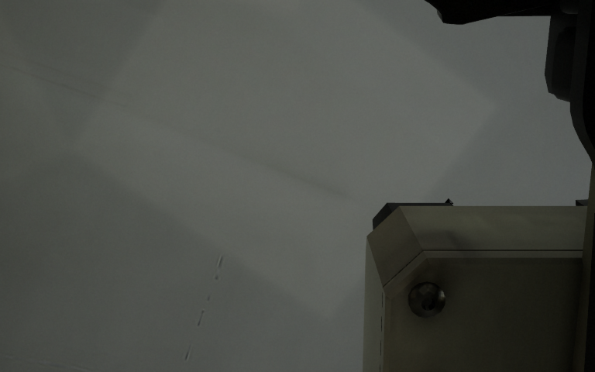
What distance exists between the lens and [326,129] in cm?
21.7

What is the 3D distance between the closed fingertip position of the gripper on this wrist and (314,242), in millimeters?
68

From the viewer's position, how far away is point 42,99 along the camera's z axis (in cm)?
19.4

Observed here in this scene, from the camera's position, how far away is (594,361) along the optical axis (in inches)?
2.65

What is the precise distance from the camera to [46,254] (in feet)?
0.605

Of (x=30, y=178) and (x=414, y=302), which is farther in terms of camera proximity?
(x=30, y=178)

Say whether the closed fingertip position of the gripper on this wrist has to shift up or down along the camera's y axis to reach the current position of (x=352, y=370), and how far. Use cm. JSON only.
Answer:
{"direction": "down", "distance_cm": 4.2}

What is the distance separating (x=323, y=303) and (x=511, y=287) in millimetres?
130

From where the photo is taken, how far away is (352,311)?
0.675 ft

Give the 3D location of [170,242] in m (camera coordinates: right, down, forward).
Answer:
(-0.036, 0.016, 0.195)

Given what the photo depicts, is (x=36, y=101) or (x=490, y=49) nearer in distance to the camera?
(x=36, y=101)

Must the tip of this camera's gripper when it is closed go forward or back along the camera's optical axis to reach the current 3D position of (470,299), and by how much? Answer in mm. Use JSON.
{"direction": "back", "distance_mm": 63}

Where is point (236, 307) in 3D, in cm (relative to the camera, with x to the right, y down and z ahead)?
(-1.8, 3.5, 19.6)

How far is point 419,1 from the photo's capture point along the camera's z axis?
0.239m

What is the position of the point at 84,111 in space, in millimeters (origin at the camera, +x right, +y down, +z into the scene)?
(-61, -22, 196)

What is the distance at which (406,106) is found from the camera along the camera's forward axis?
0.228 metres

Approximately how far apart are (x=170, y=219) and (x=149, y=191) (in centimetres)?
1.0

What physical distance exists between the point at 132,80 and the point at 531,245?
0.149 meters

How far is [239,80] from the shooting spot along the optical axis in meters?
0.212

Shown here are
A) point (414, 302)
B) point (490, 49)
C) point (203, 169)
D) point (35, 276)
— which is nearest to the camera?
point (414, 302)

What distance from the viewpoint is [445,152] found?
0.749 ft

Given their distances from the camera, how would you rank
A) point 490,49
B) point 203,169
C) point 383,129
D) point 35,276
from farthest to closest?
point 490,49 > point 383,129 > point 203,169 > point 35,276

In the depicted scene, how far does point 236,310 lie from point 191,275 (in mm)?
16

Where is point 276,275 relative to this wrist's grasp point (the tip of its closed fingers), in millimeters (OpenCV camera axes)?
(-9, 14, 62)

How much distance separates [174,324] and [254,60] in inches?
3.34

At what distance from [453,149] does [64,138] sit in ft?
0.407
